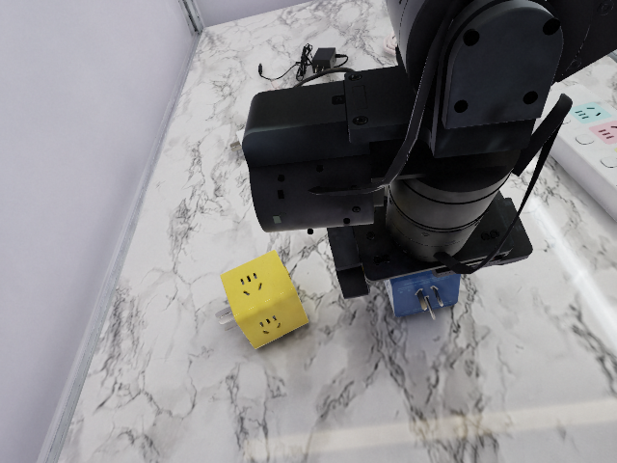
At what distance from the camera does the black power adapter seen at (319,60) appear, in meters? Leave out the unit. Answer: 0.708
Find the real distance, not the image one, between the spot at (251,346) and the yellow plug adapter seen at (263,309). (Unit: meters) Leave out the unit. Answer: 0.064
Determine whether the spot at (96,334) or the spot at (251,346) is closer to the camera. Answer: spot at (251,346)
